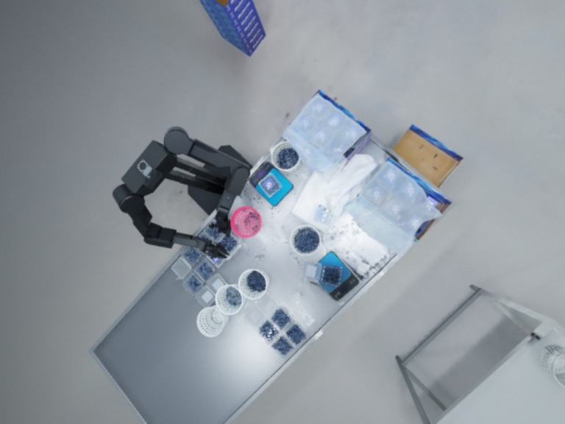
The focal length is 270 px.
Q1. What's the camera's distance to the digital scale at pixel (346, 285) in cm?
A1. 162

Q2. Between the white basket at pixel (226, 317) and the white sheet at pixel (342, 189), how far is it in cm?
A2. 108

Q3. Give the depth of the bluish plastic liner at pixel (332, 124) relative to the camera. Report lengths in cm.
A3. 155

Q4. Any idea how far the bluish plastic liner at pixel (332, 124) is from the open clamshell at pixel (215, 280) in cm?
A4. 123

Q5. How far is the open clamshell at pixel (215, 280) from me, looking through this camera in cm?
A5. 181

